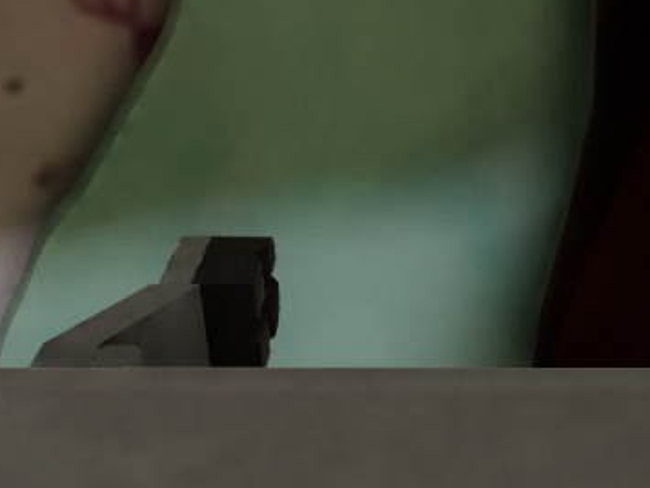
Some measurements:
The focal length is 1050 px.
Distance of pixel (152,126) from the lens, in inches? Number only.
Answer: 7.9
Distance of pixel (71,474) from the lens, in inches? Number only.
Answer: 4.5
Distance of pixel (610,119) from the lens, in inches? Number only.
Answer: 8.2
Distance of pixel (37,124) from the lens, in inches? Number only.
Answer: 7.9
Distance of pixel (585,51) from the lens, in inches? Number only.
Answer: 9.0
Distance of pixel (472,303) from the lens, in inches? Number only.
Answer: 10.0
